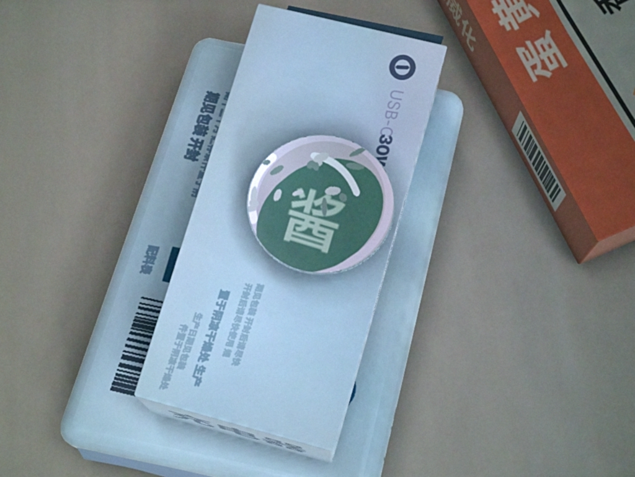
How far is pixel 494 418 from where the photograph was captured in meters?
0.354

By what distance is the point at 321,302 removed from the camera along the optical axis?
289 millimetres

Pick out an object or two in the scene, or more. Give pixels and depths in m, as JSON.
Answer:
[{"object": "small round tub", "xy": [302, 184], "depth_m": 0.283}]

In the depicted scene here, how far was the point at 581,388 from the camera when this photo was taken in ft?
1.173

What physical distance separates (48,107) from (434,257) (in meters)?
0.163

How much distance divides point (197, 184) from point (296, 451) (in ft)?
0.314

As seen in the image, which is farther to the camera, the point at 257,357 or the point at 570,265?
the point at 570,265

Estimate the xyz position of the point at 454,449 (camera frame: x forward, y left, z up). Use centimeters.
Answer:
(35.1, -4.8, -7.5)

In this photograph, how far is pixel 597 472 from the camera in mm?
348

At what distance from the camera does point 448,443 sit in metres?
0.351

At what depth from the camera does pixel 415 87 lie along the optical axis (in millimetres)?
311

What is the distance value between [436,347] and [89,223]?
139 millimetres

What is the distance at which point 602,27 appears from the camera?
37.3cm

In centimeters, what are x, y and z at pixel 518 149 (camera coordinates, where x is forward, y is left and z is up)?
(38.5, -7.8, 3.5)

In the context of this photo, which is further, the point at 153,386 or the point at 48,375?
the point at 48,375

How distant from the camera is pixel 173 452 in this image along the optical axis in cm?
30.8

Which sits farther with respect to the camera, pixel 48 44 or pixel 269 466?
pixel 48 44

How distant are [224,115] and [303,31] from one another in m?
0.038
